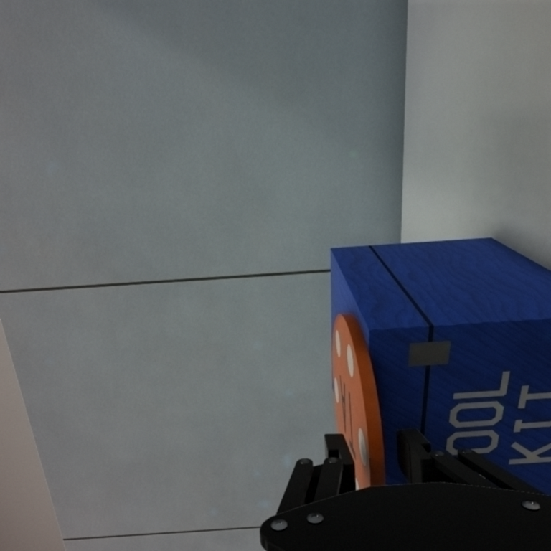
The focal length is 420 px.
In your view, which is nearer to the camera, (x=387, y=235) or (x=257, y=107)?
(x=257, y=107)

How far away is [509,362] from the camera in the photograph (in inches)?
7.38

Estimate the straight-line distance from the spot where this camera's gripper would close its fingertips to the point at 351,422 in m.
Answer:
0.025

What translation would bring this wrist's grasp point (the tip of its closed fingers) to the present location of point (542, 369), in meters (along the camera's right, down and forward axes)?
(0.079, -0.033, 0.006)

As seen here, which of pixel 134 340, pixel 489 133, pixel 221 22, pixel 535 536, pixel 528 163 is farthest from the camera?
pixel 134 340

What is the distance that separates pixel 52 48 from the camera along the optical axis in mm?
433

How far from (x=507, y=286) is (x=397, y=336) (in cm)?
7.5

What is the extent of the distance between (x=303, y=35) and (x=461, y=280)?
1.105 feet

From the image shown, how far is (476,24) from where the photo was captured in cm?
29.1

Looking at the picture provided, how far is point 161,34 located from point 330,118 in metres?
0.196

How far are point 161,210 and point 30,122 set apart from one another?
0.543ft

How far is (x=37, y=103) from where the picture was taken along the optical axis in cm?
44.9

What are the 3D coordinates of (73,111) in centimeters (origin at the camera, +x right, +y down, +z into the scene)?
(-21.9, -17.8, 45.2)

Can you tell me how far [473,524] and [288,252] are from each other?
1.330ft

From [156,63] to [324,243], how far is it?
26.8 cm

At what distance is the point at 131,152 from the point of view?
465mm

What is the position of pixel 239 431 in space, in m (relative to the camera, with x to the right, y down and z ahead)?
(-0.050, 0.216, 0.578)

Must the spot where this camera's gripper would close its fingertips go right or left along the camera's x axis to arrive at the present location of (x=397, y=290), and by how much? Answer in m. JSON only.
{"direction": "right", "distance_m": 0.022}

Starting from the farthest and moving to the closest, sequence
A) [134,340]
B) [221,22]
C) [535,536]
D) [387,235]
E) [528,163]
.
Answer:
1. [134,340]
2. [387,235]
3. [221,22]
4. [528,163]
5. [535,536]

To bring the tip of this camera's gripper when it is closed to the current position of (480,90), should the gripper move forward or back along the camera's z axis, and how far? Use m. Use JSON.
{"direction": "forward", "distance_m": 0.109}

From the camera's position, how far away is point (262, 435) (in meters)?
0.581

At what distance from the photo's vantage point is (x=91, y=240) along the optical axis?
1.622 ft

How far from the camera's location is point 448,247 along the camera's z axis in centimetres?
27.3

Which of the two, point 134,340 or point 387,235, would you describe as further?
point 134,340

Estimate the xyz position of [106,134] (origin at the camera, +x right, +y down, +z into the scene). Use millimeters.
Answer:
(-186, -155, 459)

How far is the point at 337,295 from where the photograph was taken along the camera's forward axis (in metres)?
0.268

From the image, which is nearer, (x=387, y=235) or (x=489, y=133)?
(x=489, y=133)
